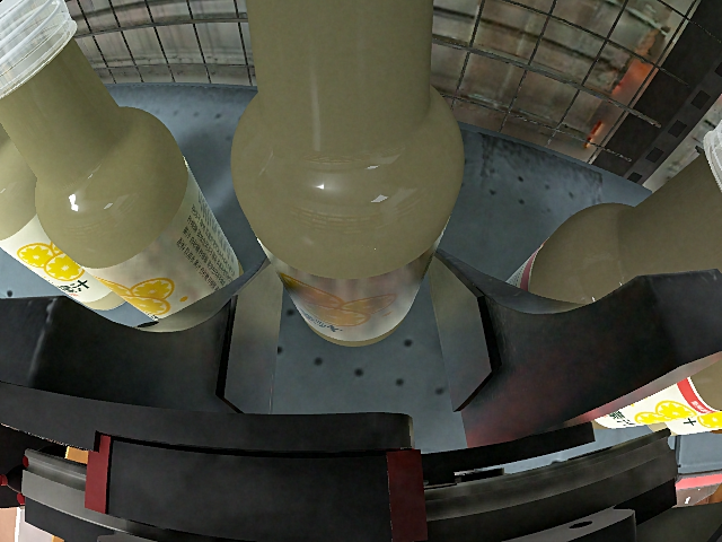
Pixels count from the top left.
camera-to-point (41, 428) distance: 0.9 in.
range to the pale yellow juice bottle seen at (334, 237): 3.0 in.
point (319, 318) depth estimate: 5.6 in.
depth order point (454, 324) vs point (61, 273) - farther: Point (61, 273).
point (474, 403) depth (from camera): 4.1 in.
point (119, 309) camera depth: 8.4 in.
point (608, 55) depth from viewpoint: 9.8 in.
